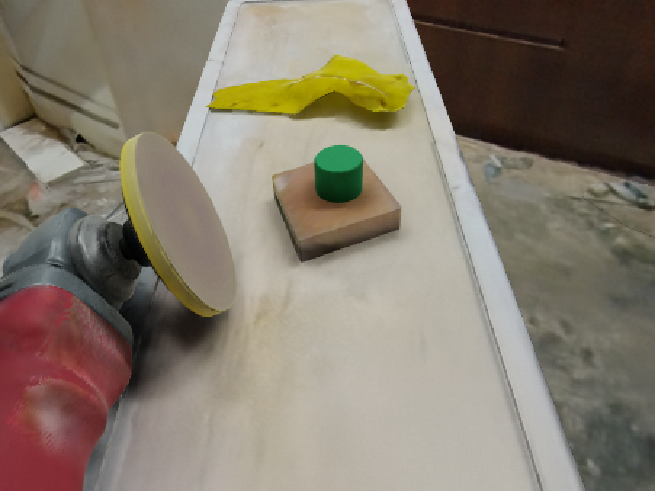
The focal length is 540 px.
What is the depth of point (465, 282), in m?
0.30
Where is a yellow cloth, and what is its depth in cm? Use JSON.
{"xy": [388, 98], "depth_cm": 42.6}
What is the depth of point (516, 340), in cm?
26.3
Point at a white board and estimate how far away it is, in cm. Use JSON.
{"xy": [39, 154], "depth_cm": 158.9}
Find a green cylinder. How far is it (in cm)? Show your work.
Position in the image: (336, 186)
Edge pixels: (338, 145), (338, 203)
Apparent size = 203 - 145 = 58 px
Actual size ≈ 3.5 cm
Depth = focal length * actual size / apparent size = 540 * 3.5 / 58 = 32.6 cm
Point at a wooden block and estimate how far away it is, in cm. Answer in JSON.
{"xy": [375, 209], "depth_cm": 32.0}
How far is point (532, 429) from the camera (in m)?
0.23
